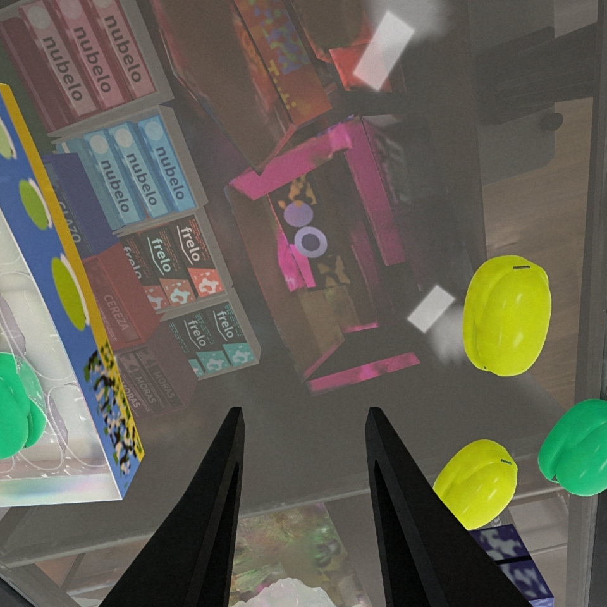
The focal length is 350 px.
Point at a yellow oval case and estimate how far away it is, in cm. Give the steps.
Position in the image: (491, 318)
Edge pixels: (496, 374), (516, 255)
Span in the image = sqrt((516 - 496)^2 + (374 - 255)^2) = 121 px
Actual span: about 5.4 cm
Depth = focal length * actual span / span in the image = 350 * 5.4 / 121 = 15.6 cm
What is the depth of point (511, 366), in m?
0.157
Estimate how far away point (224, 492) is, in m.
0.087
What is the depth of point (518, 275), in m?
0.146
